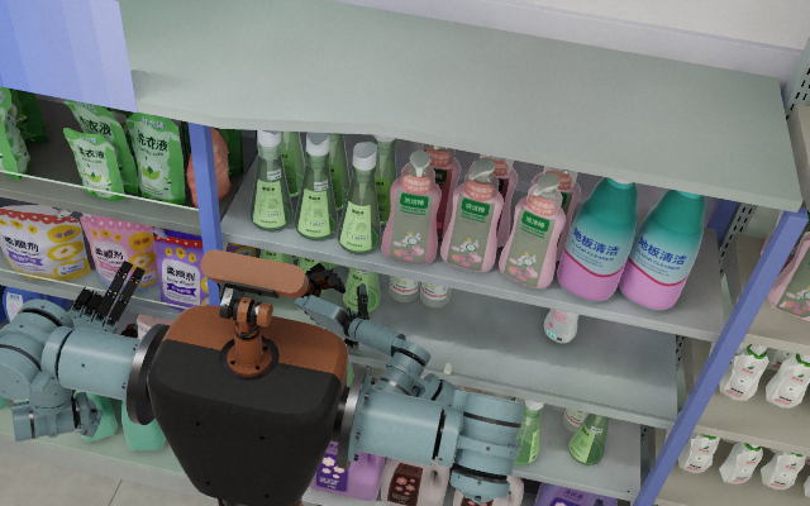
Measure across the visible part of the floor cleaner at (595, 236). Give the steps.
Real span: about 11.3 cm
Edge pixels: (570, 228), (631, 248)
Apparent span = sqrt((631 - 570)^2 + (248 - 228)^2) = 64 px
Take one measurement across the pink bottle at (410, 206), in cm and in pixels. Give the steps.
Real span: about 8.6 cm
Edge pixels: (391, 203), (437, 210)
Apparent span = sqrt((437 - 391)^2 + (210 - 203)^2) = 47 px
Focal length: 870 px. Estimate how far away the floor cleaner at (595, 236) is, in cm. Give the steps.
Distance from the camera = focal length * real span / apparent span = 870 * 11.3 / 64 = 153.6 cm
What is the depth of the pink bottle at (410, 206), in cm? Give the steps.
Distance from the camera = focal length * real span / apparent span = 870 * 8.6 / 47 = 159.2 cm
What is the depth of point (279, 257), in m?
1.958
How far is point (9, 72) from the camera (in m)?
1.426
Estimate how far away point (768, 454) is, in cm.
215.5
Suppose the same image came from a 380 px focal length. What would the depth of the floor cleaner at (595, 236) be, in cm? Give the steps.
Distance from the camera = focal length * real span / apparent span = 380 * 11.3 / 64 = 67.1 cm
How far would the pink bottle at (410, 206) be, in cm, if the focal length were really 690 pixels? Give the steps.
Distance from the camera = focal length * real span / apparent span = 690 * 8.6 / 47 = 126.3 cm
